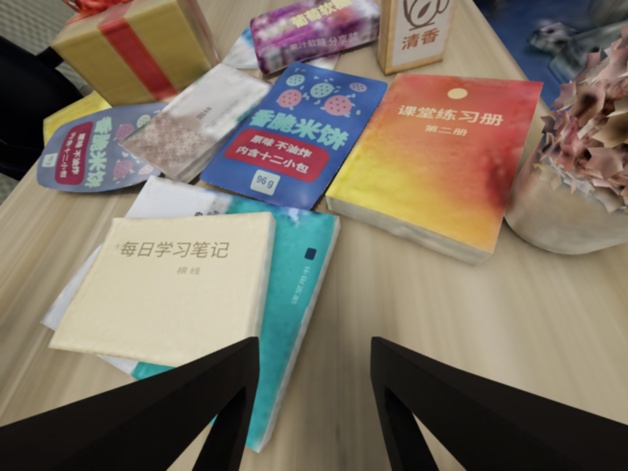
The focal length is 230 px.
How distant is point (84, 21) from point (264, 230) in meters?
0.484

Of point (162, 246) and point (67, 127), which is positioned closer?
point (162, 246)

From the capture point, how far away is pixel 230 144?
304 mm

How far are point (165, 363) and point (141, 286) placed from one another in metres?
0.080

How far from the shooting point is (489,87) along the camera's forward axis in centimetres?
25.7

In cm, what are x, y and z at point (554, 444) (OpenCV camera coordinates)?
(2.2, 1.9, 2.1)

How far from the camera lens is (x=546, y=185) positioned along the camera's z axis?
0.158 m

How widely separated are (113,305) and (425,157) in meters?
0.335

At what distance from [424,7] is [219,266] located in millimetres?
394

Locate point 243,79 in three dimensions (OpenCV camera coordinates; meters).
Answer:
(-0.117, -0.257, 0.372)

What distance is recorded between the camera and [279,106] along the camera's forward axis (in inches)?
12.32

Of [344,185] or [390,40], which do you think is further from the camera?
[390,40]

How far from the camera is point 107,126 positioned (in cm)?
39.7

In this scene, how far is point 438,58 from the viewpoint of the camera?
1.105 ft

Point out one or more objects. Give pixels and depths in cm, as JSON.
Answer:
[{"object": "orange book", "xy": [409, 184], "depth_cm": 21.8}, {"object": "blue rectangular packet", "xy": [295, 172], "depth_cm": 25.2}]

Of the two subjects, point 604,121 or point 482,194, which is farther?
point 482,194

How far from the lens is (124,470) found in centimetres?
2.4

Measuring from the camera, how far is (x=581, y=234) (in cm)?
16.0
